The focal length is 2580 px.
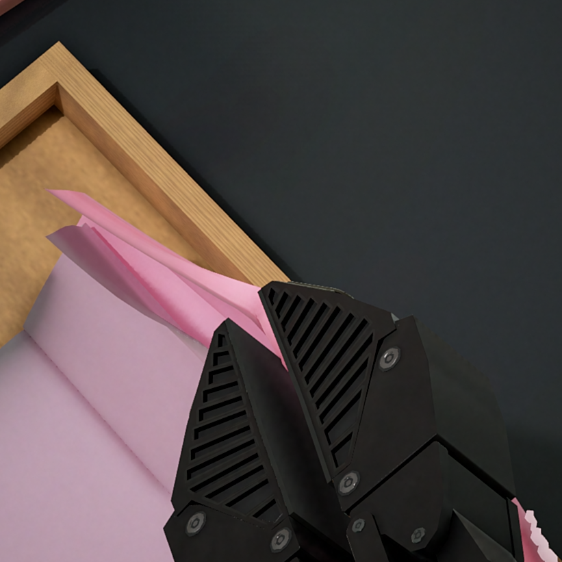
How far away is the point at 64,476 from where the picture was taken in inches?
26.09

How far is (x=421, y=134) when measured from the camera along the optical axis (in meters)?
0.717

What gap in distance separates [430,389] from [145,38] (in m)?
0.252

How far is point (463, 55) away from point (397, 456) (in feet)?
0.863

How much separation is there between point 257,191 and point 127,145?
0.045 metres

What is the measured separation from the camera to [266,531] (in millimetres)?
498

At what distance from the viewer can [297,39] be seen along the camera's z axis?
721 mm

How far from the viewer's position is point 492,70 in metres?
0.726

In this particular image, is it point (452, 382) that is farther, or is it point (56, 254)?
point (56, 254)

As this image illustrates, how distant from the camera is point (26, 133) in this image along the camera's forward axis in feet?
2.275

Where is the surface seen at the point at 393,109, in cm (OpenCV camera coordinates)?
(3.1, -4.8, 71.8)

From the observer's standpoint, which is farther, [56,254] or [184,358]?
[56,254]

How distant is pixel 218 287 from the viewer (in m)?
0.567

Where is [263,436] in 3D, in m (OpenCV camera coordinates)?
(-0.003, 0.031, 0.515)

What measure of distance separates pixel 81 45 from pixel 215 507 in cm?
23.0

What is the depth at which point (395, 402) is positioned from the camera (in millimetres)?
493

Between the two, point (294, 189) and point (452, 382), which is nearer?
point (452, 382)

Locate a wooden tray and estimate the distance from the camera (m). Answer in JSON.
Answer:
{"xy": [117, 139], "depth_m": 0.678}
